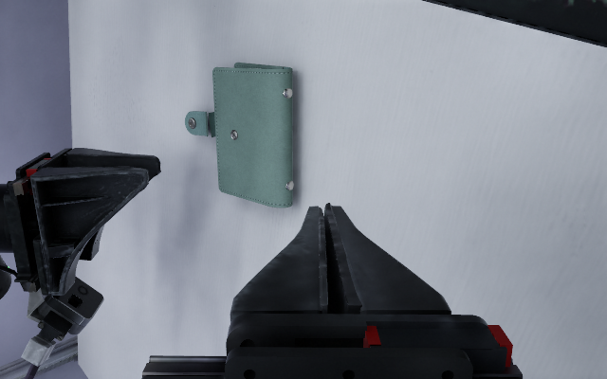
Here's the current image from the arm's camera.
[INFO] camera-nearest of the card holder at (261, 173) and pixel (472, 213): pixel (472, 213)
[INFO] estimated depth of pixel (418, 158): 31.8 cm
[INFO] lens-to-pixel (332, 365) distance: 10.2 cm
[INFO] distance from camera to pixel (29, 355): 42.7 cm
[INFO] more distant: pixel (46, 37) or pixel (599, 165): pixel (46, 37)
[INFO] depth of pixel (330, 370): 10.2 cm
